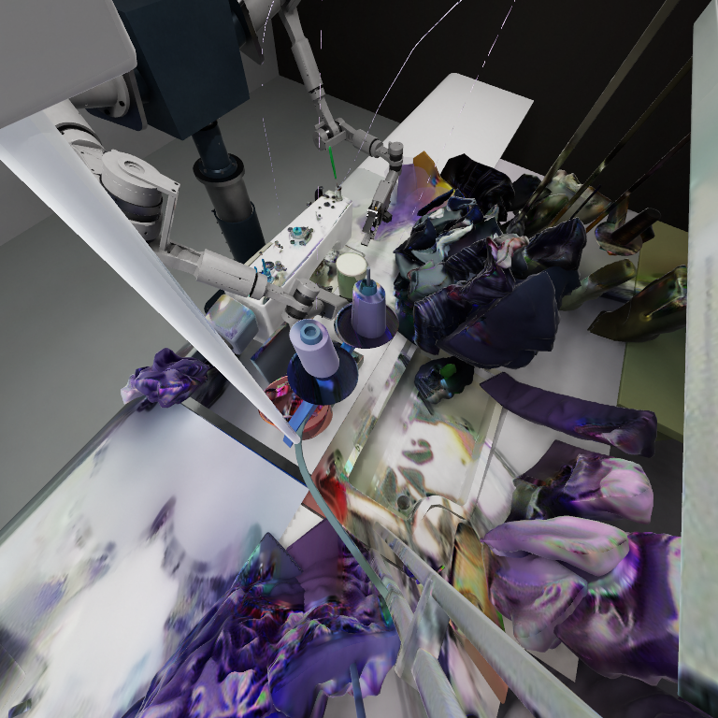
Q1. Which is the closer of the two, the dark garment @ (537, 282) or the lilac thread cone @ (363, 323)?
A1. lilac thread cone

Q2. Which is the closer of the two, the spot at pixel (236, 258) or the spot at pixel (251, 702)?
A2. spot at pixel (251, 702)

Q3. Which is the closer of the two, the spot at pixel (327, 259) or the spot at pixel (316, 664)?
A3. spot at pixel (316, 664)

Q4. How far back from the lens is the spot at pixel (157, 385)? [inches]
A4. 25.6

